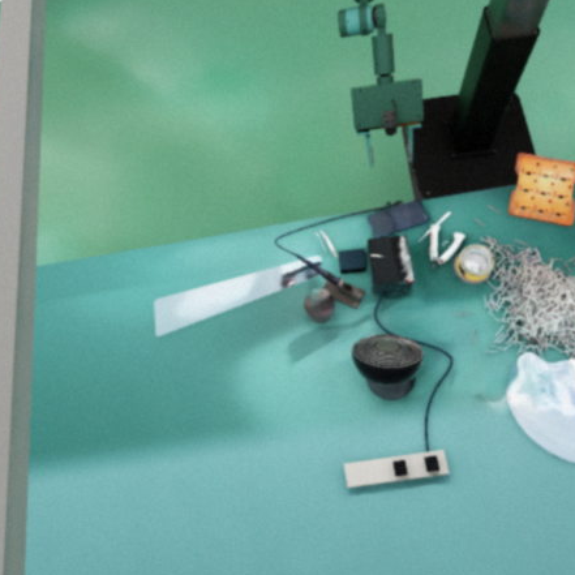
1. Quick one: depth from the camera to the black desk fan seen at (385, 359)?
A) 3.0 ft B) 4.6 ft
B
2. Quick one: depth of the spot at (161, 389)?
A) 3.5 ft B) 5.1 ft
B
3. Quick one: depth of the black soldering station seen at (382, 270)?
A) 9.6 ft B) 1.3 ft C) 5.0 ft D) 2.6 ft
C
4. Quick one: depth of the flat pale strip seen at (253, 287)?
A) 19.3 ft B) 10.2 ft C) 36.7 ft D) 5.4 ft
D
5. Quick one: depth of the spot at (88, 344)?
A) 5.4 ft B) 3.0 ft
A
